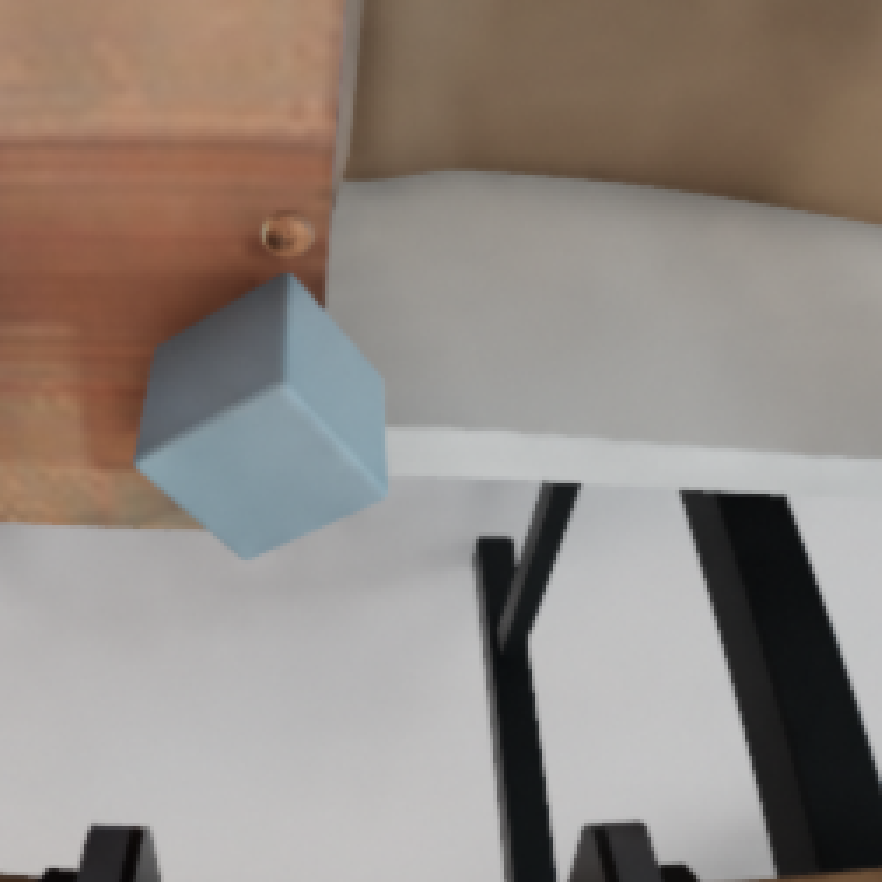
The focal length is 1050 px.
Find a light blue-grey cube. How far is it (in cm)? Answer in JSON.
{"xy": [281, 414], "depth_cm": 12.4}
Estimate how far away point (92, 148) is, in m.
0.123
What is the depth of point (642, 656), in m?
1.154
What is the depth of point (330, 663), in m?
1.157
